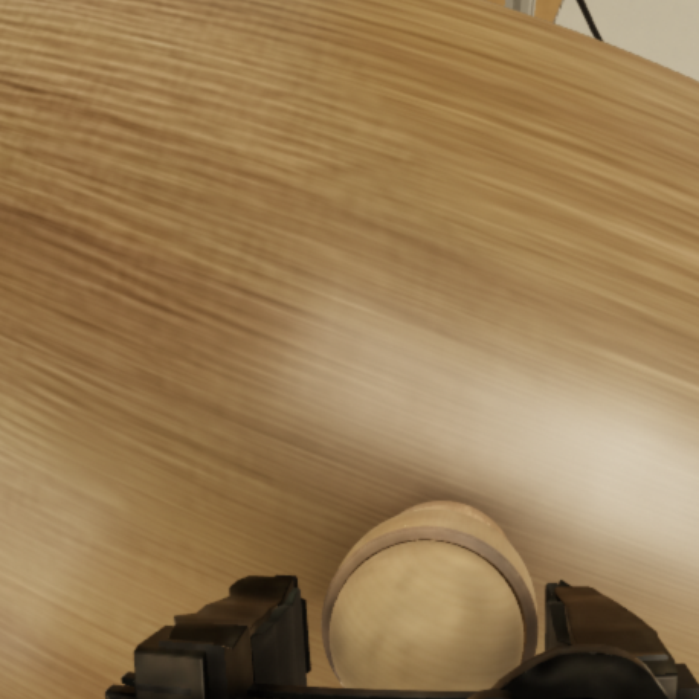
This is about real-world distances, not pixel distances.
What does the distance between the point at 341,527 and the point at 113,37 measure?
17.4cm

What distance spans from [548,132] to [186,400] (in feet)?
0.431

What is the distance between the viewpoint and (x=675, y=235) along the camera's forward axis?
20.5 centimetres

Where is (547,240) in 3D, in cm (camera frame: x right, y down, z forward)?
(5.5, -3.1, 21.2)

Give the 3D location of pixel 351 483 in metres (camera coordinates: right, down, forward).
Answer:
(0.000, 0.038, 0.220)

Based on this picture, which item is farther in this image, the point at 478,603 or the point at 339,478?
the point at 339,478

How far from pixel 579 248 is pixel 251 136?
0.336 feet

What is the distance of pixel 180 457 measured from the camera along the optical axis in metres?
0.229

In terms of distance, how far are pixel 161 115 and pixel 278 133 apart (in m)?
0.040

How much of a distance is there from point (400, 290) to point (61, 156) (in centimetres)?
12.2

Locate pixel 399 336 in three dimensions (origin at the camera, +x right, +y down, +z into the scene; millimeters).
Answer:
(14, -4, 218)

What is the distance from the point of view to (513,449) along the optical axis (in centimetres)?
21.1

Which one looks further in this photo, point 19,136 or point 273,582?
point 19,136

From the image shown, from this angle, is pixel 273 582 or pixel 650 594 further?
pixel 650 594

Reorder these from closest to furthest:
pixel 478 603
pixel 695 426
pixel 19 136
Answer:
1. pixel 478 603
2. pixel 695 426
3. pixel 19 136

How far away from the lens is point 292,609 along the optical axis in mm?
146

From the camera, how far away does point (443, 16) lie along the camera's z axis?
22.0 cm

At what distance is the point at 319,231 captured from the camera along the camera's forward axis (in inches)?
8.81

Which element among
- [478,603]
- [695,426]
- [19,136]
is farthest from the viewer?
[19,136]

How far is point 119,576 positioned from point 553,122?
0.623ft

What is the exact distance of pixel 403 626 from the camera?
140mm

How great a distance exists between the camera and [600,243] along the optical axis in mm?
209

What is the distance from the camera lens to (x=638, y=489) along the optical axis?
0.205m
